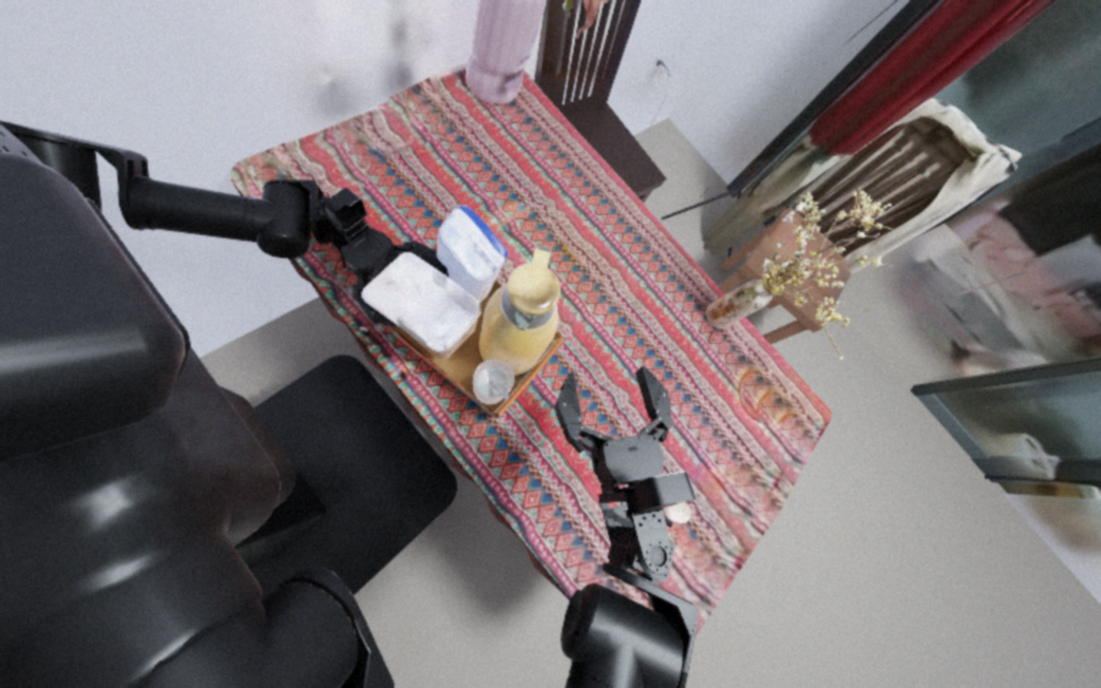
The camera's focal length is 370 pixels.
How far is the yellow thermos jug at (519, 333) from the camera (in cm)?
64.0
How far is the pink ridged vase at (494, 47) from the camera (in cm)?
87.3
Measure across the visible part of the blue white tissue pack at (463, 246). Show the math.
Actual span: about 13.7 cm
Opposite edges: (441, 224), (495, 278)
Span in pixels = sqrt((495 - 441)^2 + (278 - 224)^2) = 76 px
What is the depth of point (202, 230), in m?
0.596
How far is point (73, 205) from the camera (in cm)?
18.6
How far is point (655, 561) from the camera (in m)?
0.408
